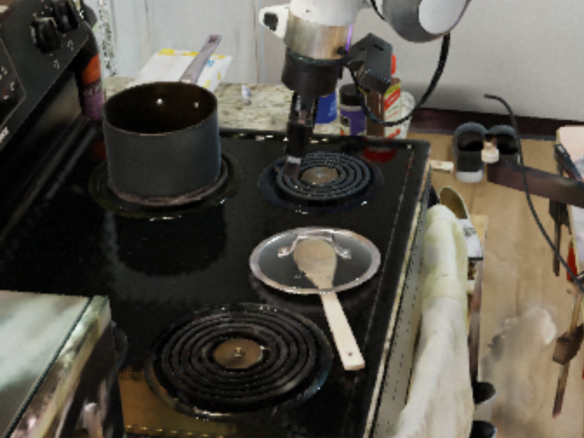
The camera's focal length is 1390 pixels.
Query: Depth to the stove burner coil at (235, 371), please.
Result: Roughly 5.6 ft.
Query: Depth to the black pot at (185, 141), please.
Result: Roughly 6.6 ft.
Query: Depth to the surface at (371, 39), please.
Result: Roughly 6.0 ft.
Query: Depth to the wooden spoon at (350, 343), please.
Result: Roughly 5.7 ft.
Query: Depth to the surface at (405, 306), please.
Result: Roughly 6.4 ft.
